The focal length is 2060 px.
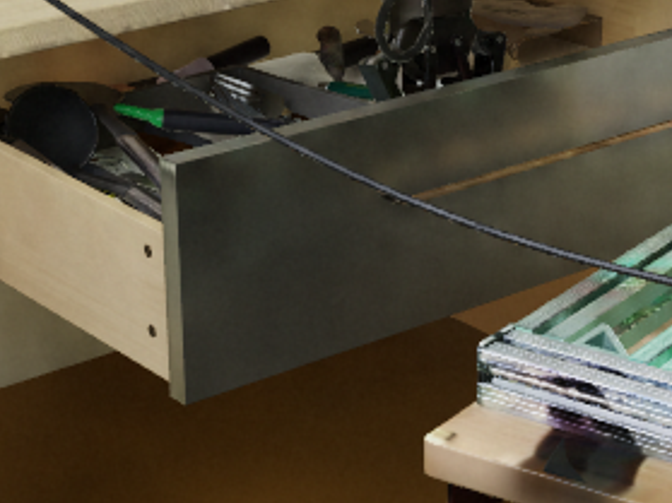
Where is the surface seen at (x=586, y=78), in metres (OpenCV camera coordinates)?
(0.200, -0.139, 1.638)

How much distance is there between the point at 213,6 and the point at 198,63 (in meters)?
0.291

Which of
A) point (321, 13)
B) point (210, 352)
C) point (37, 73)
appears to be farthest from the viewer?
point (321, 13)

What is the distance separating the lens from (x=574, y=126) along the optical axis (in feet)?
5.401

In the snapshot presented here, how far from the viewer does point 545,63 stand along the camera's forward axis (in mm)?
1623

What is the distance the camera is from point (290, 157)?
1.474m

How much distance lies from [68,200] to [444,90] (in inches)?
11.62

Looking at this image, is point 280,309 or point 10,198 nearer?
point 280,309

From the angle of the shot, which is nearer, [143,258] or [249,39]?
[143,258]

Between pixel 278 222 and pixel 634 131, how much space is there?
0.336 metres

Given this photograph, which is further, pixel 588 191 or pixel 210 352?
pixel 588 191

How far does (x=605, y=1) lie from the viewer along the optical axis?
7.062 feet

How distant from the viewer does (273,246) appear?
1489 millimetres

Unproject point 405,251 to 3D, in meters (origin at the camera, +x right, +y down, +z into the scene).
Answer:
(0.053, 0.000, 1.572)

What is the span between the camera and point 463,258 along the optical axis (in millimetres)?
1613

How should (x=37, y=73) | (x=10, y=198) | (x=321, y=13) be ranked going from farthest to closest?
(x=321, y=13), (x=37, y=73), (x=10, y=198)

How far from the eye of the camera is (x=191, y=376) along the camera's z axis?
147.8cm

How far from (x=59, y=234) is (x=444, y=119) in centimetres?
30.7

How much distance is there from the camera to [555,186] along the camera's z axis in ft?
5.424

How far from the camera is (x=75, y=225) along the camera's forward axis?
1555mm

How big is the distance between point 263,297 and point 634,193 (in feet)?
1.254

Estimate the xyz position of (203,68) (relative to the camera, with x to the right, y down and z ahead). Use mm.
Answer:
(-129, -178, 2007)

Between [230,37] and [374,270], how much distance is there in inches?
24.02
